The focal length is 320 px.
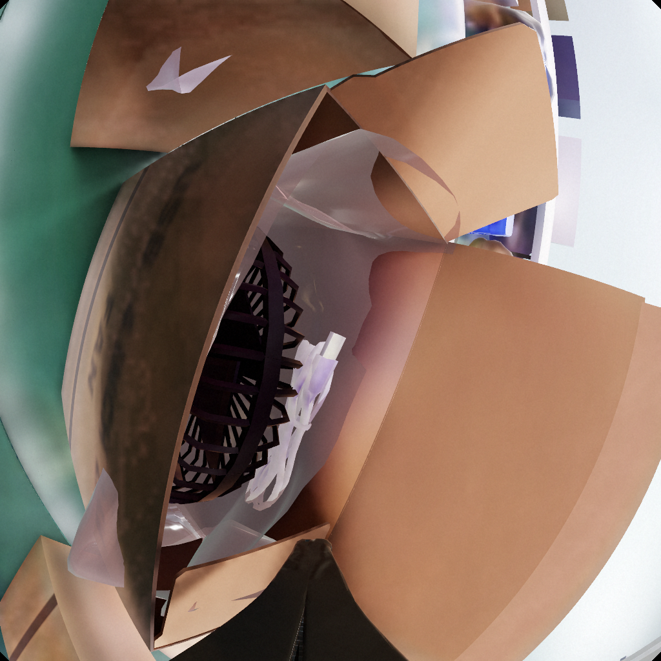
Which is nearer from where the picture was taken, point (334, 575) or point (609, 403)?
point (334, 575)

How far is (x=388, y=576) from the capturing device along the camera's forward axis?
0.356 feet

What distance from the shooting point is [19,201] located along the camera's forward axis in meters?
0.141

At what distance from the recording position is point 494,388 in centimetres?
10.6

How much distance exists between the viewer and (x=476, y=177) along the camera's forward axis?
0.089 meters

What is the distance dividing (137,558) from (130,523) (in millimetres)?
11

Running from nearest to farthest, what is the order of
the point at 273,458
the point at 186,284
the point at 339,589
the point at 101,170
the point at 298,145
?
the point at 339,589 → the point at 186,284 → the point at 298,145 → the point at 273,458 → the point at 101,170

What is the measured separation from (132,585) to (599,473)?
166 millimetres

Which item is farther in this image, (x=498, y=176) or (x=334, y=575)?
(x=498, y=176)

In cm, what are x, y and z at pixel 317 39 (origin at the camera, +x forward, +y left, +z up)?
(7.0, 0.4, 9.1)

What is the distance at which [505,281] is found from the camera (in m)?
0.110

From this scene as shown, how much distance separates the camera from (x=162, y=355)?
0.223 feet

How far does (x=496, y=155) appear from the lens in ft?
0.259

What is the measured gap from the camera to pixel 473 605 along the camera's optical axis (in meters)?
0.086

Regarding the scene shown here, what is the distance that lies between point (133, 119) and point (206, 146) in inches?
4.18

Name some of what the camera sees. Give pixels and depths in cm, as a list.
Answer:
- translucent plastic film (167, 70): 8.0 cm

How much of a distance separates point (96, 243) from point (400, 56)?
249 millimetres

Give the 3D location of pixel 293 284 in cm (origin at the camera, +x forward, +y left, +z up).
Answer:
(13.6, 1.6, 2.0)
